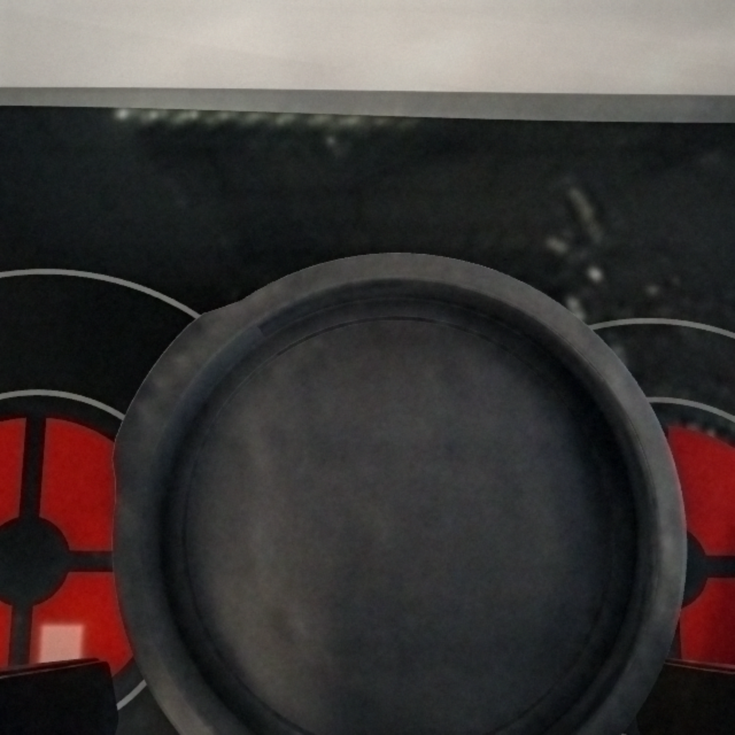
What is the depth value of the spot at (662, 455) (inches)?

about 3.7in

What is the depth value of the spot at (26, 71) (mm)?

about 167mm

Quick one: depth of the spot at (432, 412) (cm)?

about 10.3cm

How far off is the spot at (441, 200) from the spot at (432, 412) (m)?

about 0.068m

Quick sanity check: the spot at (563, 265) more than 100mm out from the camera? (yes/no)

yes

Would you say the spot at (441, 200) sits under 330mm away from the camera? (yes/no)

yes

